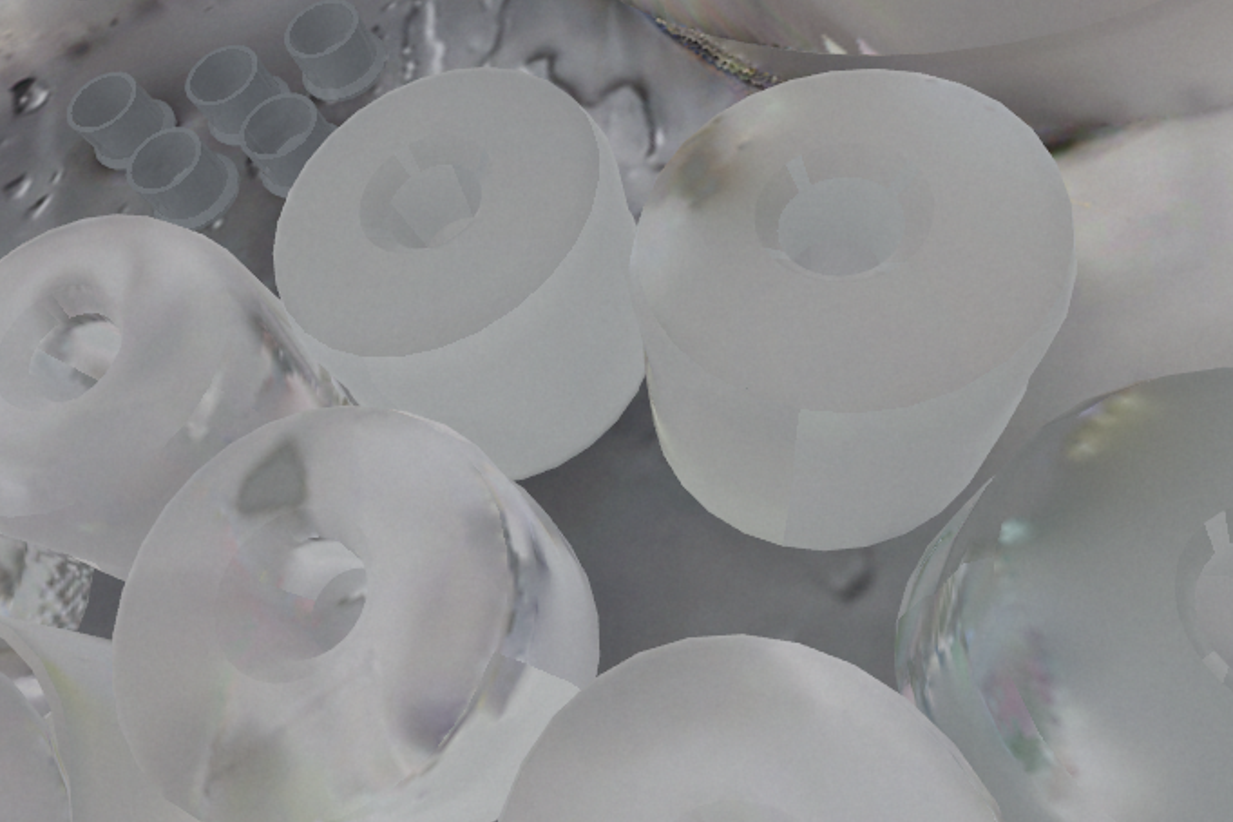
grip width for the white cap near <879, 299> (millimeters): 54
